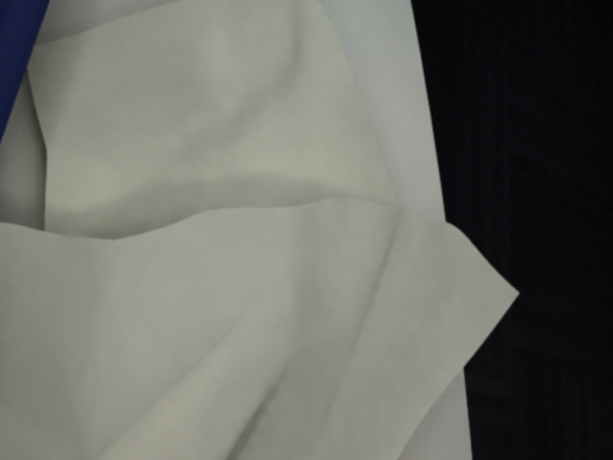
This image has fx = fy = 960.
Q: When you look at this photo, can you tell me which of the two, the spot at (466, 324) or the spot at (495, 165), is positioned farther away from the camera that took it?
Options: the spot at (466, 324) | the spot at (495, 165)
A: the spot at (495, 165)
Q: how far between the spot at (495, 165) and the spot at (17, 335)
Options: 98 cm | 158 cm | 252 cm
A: 158 cm
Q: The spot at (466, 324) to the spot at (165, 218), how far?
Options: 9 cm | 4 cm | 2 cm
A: 9 cm
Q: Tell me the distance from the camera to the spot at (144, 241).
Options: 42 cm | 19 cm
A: 19 cm
